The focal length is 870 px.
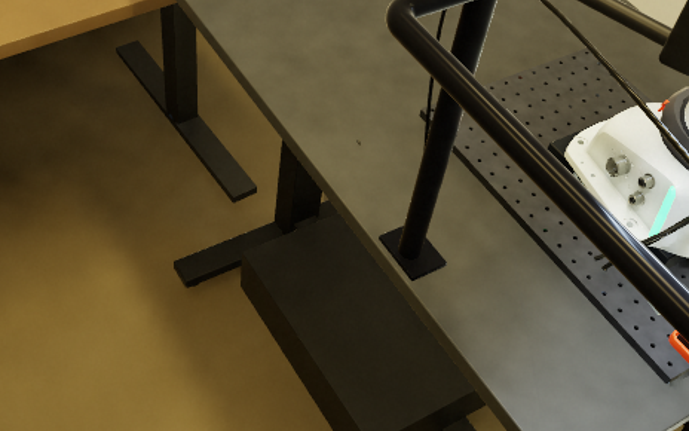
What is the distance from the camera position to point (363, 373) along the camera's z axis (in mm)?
1613

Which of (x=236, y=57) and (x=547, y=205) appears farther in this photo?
(x=236, y=57)

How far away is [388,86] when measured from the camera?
119.6cm

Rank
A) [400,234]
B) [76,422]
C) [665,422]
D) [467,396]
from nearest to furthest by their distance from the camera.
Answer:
[665,422]
[400,234]
[467,396]
[76,422]

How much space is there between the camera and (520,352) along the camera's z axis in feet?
3.093

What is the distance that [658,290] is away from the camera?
1.734 feet

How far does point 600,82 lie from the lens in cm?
123.7

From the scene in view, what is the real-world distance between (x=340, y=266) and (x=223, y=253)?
0.338 metres

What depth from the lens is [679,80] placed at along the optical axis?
4.200 feet

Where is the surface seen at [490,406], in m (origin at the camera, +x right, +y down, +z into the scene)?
(0.153, 0.200, 0.917)

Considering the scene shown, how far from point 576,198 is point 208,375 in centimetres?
138.3

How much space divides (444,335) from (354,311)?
29.87 inches

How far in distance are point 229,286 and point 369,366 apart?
48.6cm

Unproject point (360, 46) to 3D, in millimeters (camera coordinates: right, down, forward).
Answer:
(22, -242, 1244)

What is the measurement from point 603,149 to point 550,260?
5.86 inches

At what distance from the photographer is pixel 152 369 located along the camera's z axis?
5.978 feet

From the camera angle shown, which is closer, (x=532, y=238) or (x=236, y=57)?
(x=532, y=238)

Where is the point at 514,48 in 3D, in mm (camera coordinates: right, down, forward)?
(250, -246, 1284)

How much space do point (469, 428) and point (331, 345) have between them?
323mm

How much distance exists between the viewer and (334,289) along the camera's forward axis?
68.02 inches

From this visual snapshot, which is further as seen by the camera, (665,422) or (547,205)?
(547,205)

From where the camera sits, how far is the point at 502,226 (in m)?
1.056

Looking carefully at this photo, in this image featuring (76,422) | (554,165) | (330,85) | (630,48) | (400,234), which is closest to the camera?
(554,165)
